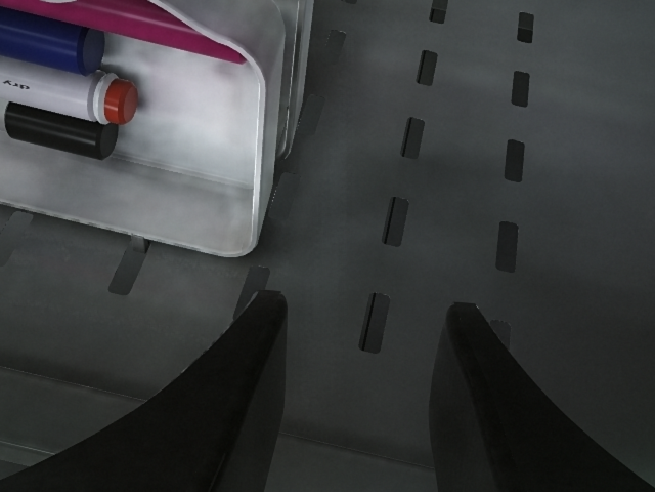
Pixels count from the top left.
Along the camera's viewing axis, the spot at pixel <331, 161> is 249 millimeters out.
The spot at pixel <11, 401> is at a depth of 181 millimeters.
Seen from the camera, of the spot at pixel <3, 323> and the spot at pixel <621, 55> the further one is the spot at pixel <621, 55>.
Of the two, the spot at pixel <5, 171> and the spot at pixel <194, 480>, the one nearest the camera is the spot at pixel <194, 480>.
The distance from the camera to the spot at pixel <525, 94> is 762 millimeters.
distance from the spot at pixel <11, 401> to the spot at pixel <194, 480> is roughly 134 millimeters
